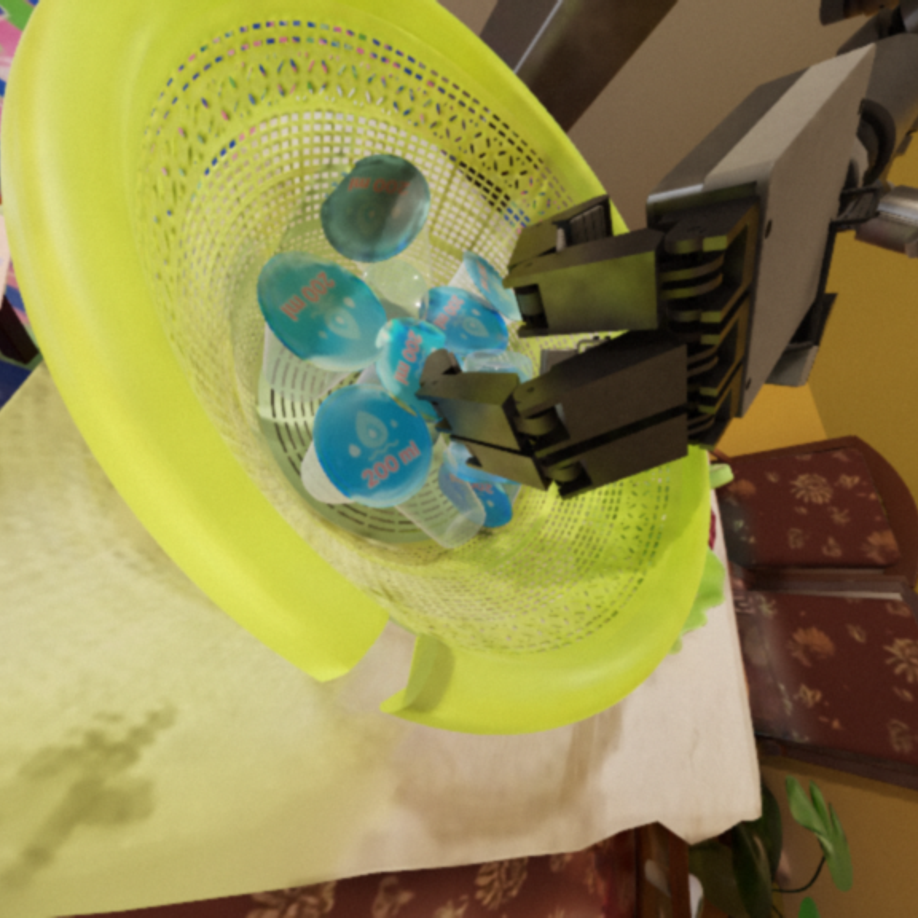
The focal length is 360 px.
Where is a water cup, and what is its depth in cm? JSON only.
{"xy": [349, 459], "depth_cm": 18.7}
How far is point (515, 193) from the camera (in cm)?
28.2
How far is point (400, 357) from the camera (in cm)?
22.2
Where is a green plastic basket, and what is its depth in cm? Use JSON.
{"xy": [109, 262], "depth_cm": 7.5}
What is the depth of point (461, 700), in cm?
9.7
